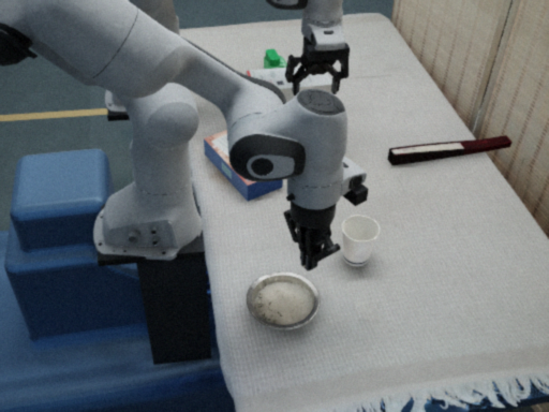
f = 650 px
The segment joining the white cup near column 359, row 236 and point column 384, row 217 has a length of 0.12 m.
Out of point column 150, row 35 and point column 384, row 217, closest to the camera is point column 150, row 35.
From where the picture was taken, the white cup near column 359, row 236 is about 1.33 m away.
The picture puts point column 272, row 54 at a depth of 1.82 m.
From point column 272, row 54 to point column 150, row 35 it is 1.03 m.
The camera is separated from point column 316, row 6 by 1.37 m.
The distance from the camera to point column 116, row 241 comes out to 1.30 m.
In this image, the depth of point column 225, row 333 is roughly 1.19 m.
